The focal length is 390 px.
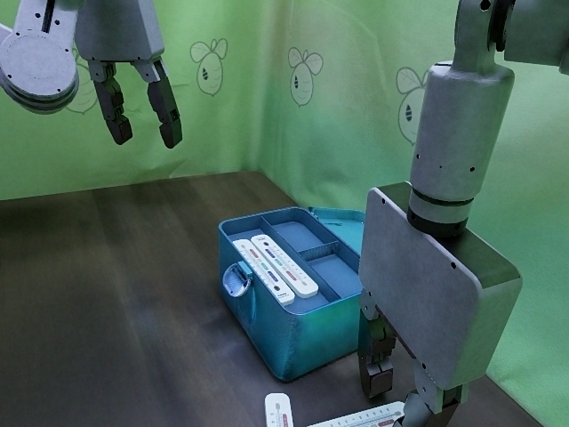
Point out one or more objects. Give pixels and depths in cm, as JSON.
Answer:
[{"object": "white thermometer", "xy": [270, 247], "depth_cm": 58.9}, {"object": "teal box", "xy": [265, 321], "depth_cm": 51.0}]

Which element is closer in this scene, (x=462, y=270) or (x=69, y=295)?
(x=462, y=270)

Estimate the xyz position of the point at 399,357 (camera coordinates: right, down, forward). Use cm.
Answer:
(17.0, 21.2, 58.2)

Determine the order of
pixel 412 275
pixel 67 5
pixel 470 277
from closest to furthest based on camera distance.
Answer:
pixel 470 277 < pixel 412 275 < pixel 67 5

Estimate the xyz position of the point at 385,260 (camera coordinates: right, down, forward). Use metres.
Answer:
(0.098, 0.045, 0.383)

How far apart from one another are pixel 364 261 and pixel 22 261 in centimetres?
57.8

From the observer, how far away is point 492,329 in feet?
0.979

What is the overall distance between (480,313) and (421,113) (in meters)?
0.148

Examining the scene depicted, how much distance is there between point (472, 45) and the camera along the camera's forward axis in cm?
23.4

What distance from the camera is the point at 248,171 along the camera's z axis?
42.60 inches

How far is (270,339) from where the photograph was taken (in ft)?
1.665

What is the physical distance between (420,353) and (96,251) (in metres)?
0.584

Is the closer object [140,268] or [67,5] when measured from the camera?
[67,5]

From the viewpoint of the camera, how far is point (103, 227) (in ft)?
2.543

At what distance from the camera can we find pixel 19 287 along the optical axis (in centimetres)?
61.1

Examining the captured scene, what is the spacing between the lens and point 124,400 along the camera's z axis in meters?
0.474

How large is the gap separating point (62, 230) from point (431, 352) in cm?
69.1

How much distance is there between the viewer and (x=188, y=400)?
0.483 metres
